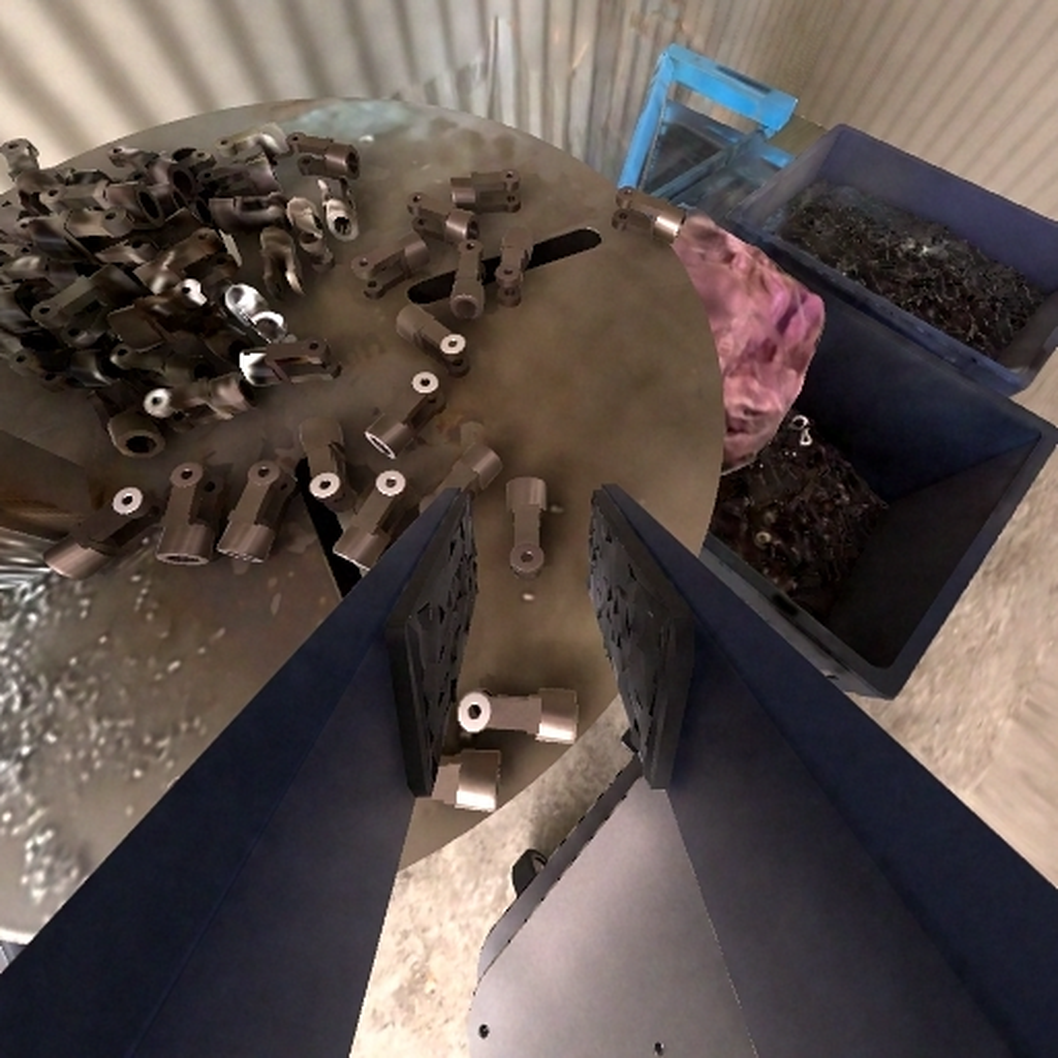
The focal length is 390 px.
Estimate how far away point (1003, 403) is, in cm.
34.5
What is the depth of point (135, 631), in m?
0.127
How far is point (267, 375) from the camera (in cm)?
15.1
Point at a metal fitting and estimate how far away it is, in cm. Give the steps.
Position in the image: (532, 501)
Opposite edges: (525, 477), (525, 580)
Apparent span = 580 - 477 = 103 px
True span ≈ 3.4 cm
Distance = focal length * true span / apparent span = 390 * 3.4 / 103 = 12.9 cm
